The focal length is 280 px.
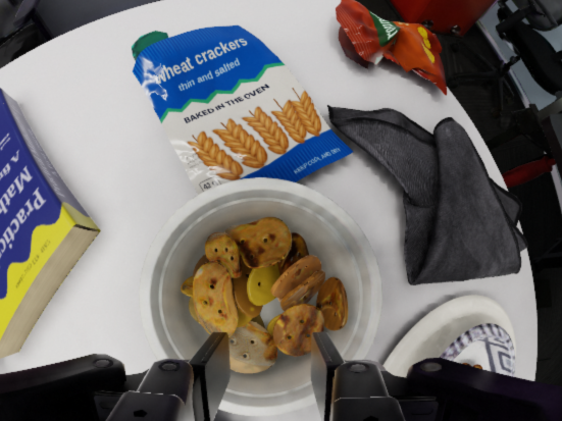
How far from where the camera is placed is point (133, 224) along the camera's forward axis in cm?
21.3

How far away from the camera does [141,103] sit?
0.774 feet

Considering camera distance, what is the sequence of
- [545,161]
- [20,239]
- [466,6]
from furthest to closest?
[466,6]
[545,161]
[20,239]

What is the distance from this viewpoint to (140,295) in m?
0.148

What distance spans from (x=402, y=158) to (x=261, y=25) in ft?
0.719

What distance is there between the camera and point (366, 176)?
0.811ft

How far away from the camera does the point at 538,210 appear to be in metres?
1.185

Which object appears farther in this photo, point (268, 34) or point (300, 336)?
point (268, 34)

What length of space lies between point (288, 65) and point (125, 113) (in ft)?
0.568

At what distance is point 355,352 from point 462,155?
0.211 metres

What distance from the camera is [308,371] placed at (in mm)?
169

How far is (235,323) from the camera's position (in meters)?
0.179

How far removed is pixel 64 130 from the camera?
22.1 cm

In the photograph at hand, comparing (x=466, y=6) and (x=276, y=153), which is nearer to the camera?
(x=276, y=153)

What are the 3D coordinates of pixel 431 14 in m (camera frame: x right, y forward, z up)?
(0.901, 1.178, 1.173)

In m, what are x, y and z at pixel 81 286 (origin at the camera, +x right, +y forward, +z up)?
(-0.180, 0.196, -0.068)

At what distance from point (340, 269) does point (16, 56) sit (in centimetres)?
119.6
